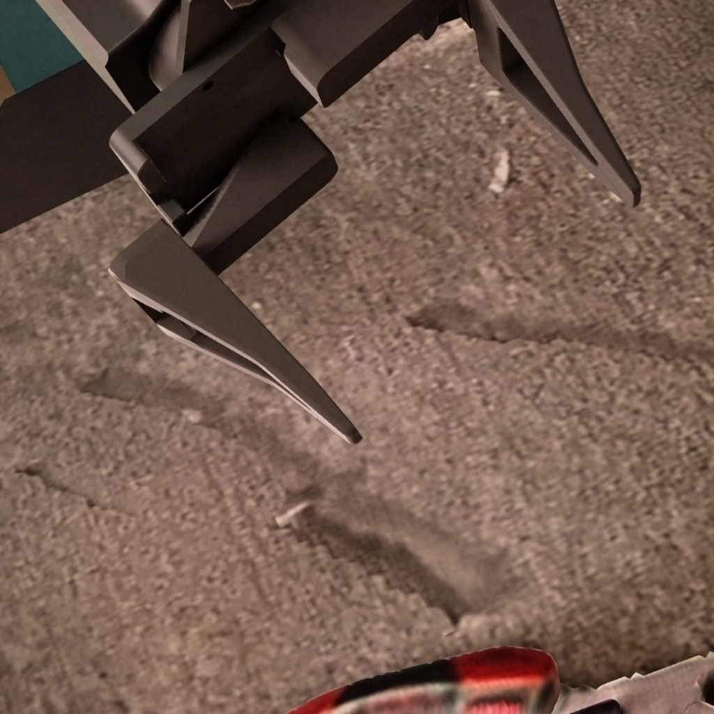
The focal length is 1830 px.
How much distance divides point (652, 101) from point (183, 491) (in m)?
0.225

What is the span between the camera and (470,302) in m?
0.644

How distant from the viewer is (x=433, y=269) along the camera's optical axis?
2.154 ft

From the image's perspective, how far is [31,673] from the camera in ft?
1.968

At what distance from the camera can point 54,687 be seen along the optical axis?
59.4cm

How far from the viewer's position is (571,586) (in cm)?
57.0

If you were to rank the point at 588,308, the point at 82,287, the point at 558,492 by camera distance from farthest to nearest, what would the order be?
the point at 82,287 > the point at 588,308 > the point at 558,492

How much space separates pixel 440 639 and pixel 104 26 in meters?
0.213

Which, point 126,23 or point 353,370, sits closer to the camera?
point 126,23

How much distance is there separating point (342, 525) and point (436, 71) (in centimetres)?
20.3

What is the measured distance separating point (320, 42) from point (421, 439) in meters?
0.169

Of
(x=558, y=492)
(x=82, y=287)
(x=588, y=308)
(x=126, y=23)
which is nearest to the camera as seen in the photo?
(x=126, y=23)

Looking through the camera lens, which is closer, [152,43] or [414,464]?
[152,43]

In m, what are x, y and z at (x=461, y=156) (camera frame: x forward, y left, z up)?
(0.685, -0.039, 0.075)

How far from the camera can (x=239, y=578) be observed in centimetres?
60.1

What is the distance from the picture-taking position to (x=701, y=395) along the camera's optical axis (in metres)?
0.599

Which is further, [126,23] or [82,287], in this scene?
[82,287]

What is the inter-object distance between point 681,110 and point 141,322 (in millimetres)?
213

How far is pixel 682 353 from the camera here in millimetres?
610

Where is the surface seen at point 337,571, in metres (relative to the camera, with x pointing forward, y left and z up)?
(0.594, 0.006, -0.070)

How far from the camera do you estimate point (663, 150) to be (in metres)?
0.662

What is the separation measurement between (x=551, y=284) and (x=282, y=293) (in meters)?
0.099

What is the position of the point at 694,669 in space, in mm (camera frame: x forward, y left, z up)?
(529, -98, -90)
